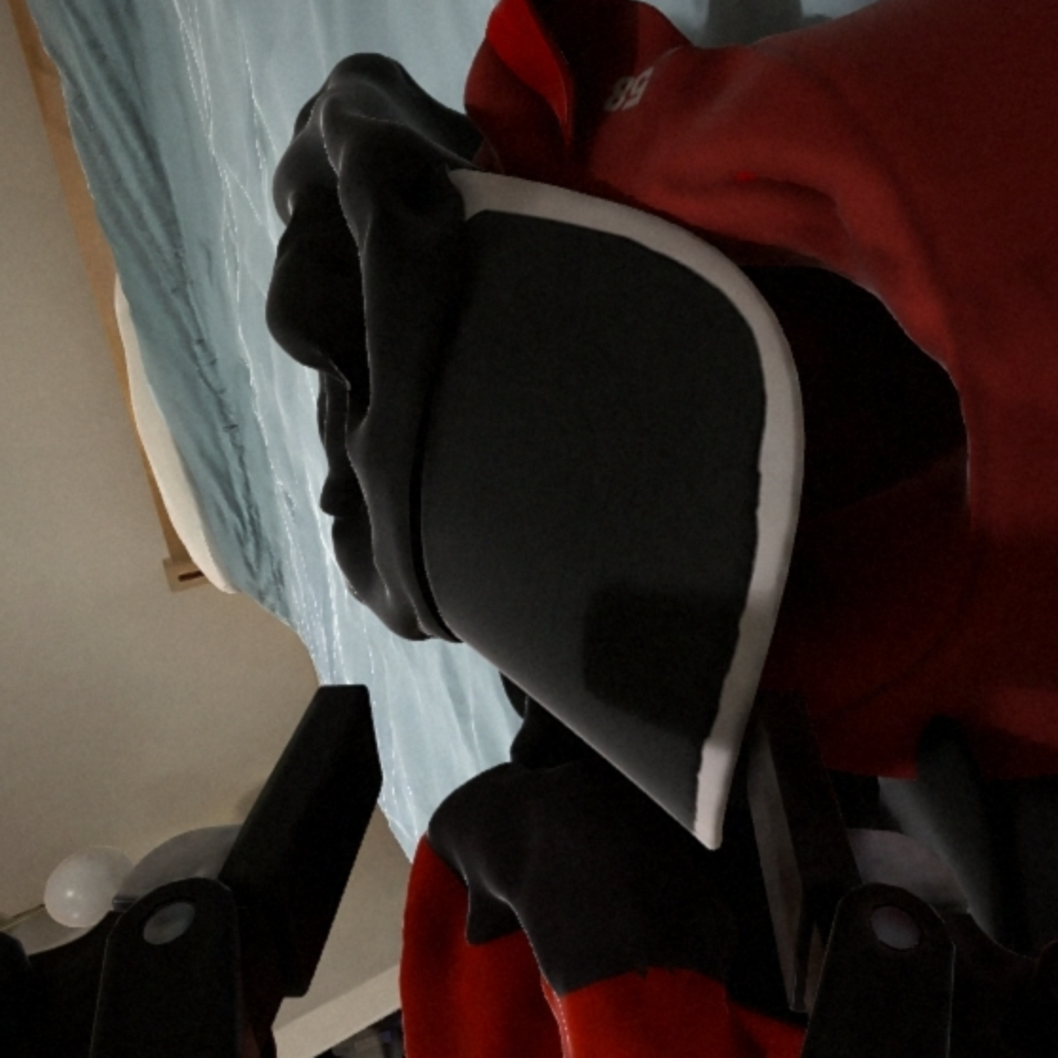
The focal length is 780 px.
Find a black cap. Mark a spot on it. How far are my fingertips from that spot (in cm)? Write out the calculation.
Where the fingertips would meet: pixel (563, 713), depth ≈ 13.0 cm
Black cap: pixel (567, 539), depth ≈ 13.5 cm
Forward = object depth − fingertip depth = 13.5 − 13.0 = 0.5 cm
Right of the fingertips ≈ 0.0 cm
Down from the fingertips ≈ -2.9 cm
Straight-line distance = √(forward² + right² + down²) = √(0.5² + 0.0² + (-2.9)²) = 2.9 cm
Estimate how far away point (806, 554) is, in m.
0.155
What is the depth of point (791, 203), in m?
0.133
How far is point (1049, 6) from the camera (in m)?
0.118
